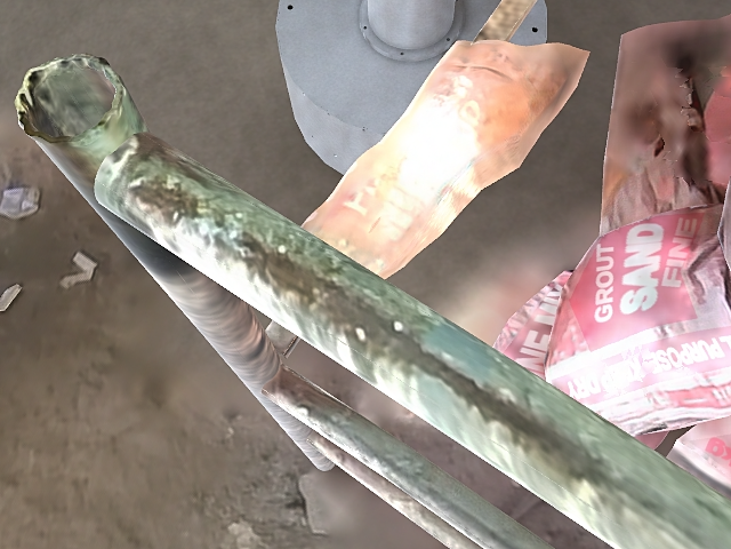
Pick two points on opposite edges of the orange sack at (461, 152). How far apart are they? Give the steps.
Actual size ≈ 12.6 cm
Edges: (407, 107), (495, 181)
Size in pixels = √((495 − 407)² + (181 − 107)²) = 115 px
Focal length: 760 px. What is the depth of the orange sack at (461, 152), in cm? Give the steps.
Distance from the camera = focal length × actual size / size in pixels = 760 × 12.6 / 115 = 83.3 cm
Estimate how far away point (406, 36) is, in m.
1.360
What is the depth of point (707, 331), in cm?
100.8
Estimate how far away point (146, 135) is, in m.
0.328
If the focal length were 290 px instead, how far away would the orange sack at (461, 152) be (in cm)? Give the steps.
Distance from the camera = focal length × actual size / size in pixels = 290 × 12.6 / 115 = 31.8 cm
